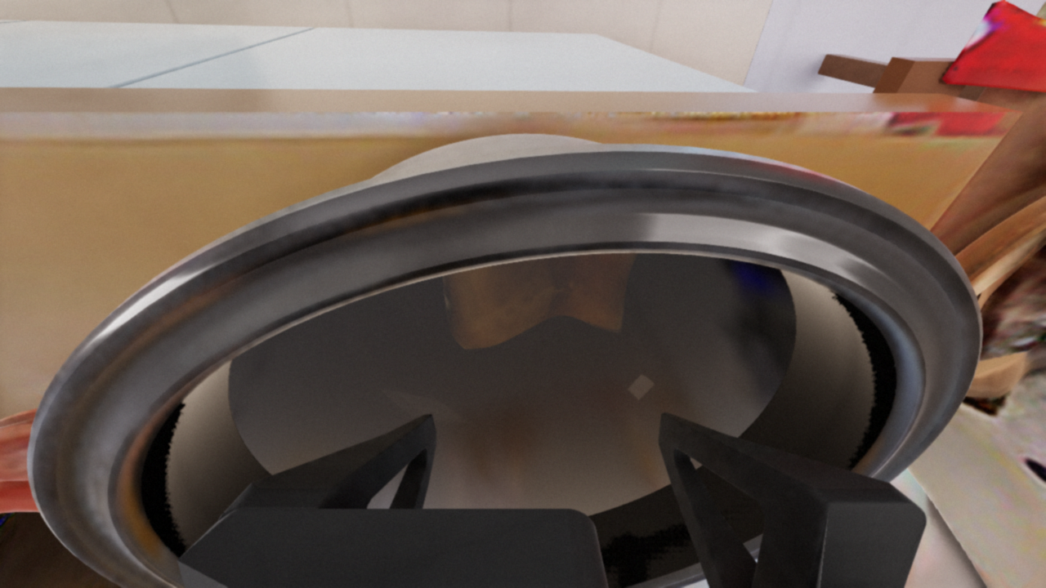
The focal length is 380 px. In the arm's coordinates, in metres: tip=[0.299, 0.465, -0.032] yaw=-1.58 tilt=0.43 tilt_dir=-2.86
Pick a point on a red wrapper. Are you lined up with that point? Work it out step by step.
Red wrapper: pixel (1010, 55)
Spot straight below the gripper: (545, 416)
Error right in the picture ≈ 0.260 m
Error up in the picture ≈ 0.108 m
Picture right, in the arm's axes = (cos(yaw), sin(yaw)) = (cos(-1.58), sin(-1.58)) = (-0.009, -1.000)
Picture up, in the arm's axes = (-sin(yaw), cos(yaw)) = (1.000, -0.009)
Move = error right × picture right + error up × picture up = 0.260 × (-0.009, -1.000) + 0.108 × (1.000, -0.009) = (0.106, -0.261) m
New position = tip + move = (0.299, 0.465) + (0.106, -0.261) = (0.405, 0.204) m
Length of the move = √(0.106² + (-0.261)²) = 0.282 m
Lined up (within 0.02 m)? 0.282 ≥ 0.02, so no
